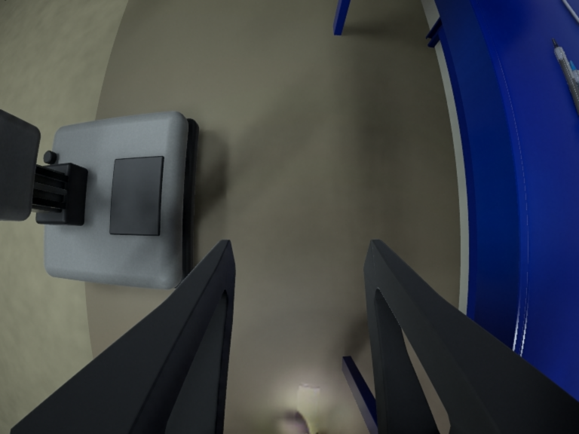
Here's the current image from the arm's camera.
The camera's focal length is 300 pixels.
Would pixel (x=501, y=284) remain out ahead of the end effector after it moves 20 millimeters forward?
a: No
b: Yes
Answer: b: Yes
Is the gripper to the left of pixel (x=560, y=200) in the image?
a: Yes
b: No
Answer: a: Yes
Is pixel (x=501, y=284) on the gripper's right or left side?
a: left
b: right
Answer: b: right
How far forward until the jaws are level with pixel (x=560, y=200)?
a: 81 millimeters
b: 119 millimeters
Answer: a: 81 millimeters
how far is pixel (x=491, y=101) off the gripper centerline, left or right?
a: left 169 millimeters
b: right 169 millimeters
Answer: b: right 169 millimeters
